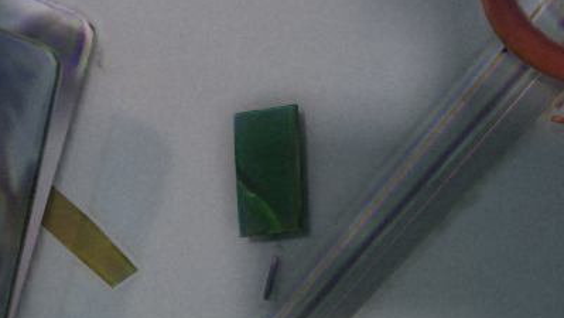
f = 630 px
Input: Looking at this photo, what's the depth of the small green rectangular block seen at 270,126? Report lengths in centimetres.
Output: About 20.1 centimetres
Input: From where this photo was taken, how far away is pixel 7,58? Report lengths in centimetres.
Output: About 16.2 centimetres
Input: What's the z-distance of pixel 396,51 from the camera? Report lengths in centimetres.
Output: About 19.9 centimetres
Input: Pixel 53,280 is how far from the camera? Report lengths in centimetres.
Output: About 22.0 centimetres
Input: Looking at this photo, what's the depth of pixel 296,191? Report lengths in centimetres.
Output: About 20.9 centimetres
